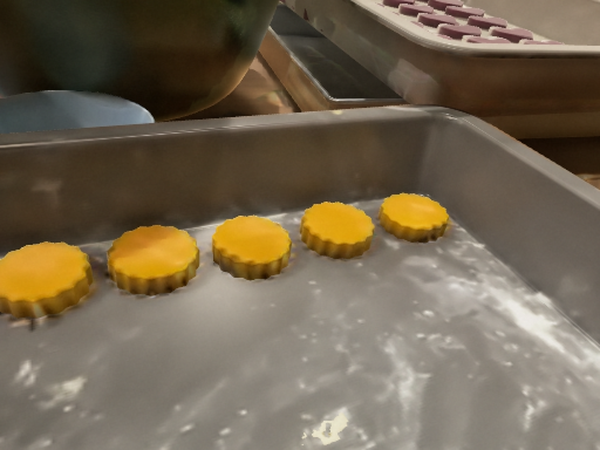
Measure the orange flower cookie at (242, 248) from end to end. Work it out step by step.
Actual size ≈ 3.5 cm
Edge pixels: (212, 248), (291, 248)
Size in the image = 291 - 212 = 79 px
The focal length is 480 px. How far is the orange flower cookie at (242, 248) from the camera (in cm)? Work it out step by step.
Depth = focal length · actual size / size in the image = 480 · 3.5 / 79 = 21.3 cm
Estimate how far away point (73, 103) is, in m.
0.27
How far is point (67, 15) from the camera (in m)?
0.23
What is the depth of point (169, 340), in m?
0.18
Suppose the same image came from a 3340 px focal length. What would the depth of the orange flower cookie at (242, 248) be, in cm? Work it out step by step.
Depth = focal length · actual size / size in the image = 3340 · 3.5 / 79 = 148.0 cm
